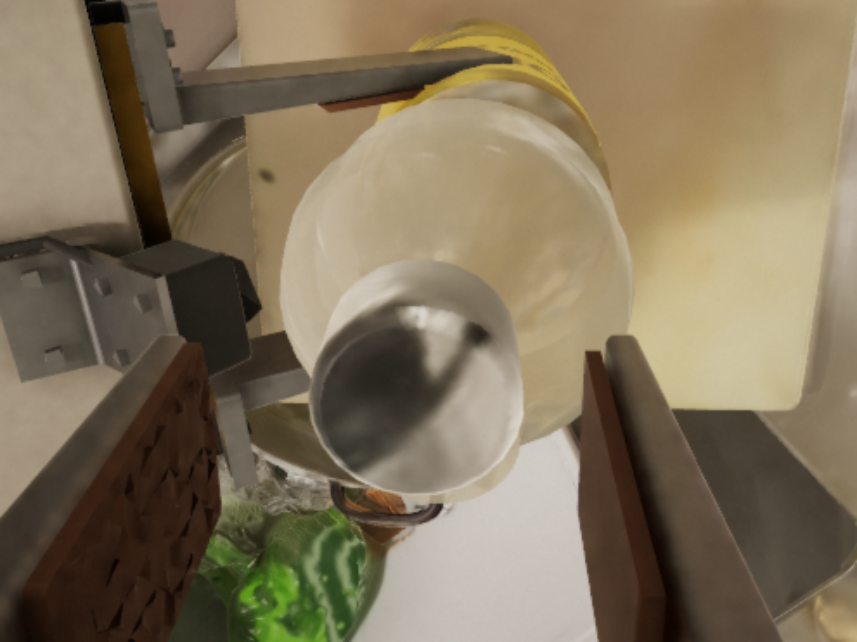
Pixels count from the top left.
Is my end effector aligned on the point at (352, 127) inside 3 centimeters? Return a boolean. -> false
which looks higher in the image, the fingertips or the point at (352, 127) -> the point at (352, 127)
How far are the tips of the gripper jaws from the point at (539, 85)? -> around 12 centimeters
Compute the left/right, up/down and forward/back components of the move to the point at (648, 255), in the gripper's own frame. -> 8 centimeters to the right; 7 centimeters down; 25 centimeters forward
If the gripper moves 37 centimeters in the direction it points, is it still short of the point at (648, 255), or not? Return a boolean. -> false
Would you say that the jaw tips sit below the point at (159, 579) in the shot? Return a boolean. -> false
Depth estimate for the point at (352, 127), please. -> around 36 centimeters
